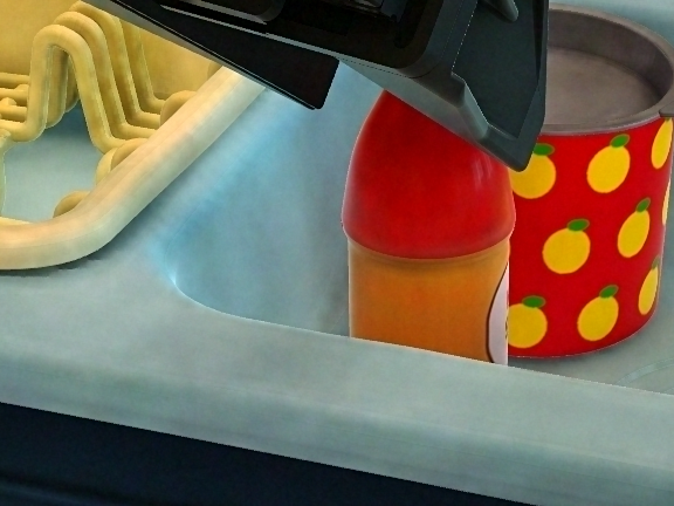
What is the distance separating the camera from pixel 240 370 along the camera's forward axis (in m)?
0.505

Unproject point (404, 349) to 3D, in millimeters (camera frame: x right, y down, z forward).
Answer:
(12, 18, 511)

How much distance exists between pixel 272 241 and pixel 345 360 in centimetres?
9.5

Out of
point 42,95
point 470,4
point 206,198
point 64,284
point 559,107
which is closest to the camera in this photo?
point 470,4

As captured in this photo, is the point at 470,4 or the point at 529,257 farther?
the point at 529,257

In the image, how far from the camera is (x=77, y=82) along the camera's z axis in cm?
66.0

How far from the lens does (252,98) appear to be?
0.605 m

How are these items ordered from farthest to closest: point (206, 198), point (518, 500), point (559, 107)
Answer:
point (559, 107) > point (206, 198) > point (518, 500)

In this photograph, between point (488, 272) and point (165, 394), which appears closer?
point (165, 394)

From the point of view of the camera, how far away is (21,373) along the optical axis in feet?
1.692

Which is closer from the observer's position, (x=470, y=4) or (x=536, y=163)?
(x=470, y=4)

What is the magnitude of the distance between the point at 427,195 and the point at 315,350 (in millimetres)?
47

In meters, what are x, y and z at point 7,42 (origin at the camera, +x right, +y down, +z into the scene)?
(-0.083, -0.053, 0.700)

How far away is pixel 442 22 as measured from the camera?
0.452 m

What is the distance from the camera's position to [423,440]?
49.0 centimetres

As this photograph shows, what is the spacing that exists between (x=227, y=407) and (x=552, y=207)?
12.1 cm

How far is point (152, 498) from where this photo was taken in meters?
0.544

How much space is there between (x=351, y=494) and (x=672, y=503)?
72mm

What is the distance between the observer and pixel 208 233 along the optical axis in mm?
570

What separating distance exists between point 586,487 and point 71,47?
0.223m

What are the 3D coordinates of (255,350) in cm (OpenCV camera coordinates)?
(-1.5, 1.8, 51.1)

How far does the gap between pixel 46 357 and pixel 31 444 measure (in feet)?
0.130

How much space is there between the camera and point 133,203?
0.556 metres
